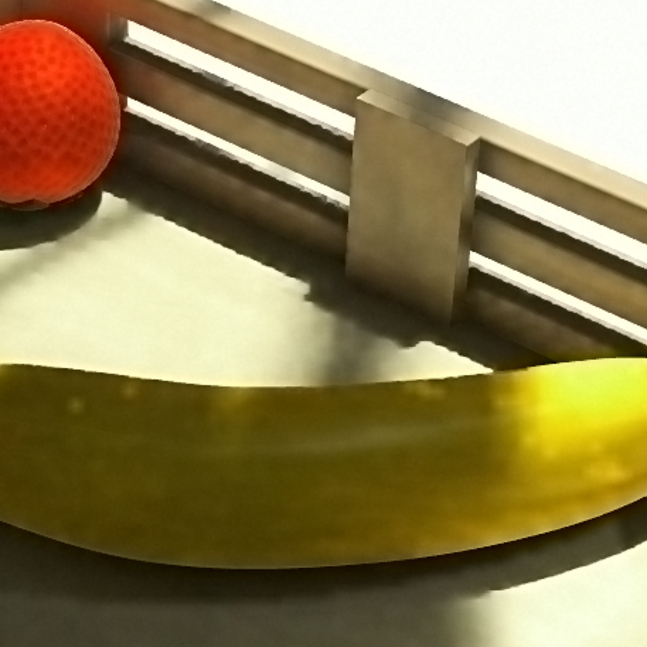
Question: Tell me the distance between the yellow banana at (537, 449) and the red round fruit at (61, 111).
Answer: 0.156 m.

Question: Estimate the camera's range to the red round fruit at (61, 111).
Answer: 0.688 m.

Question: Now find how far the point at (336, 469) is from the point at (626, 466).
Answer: 0.063 m.

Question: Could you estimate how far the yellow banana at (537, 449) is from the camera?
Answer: 0.596 m.

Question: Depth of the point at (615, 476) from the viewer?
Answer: 0.606 m.

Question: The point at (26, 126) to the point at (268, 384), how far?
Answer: 0.084 m.

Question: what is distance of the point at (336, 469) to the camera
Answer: 0.584 m.

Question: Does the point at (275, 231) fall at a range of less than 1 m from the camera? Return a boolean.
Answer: True

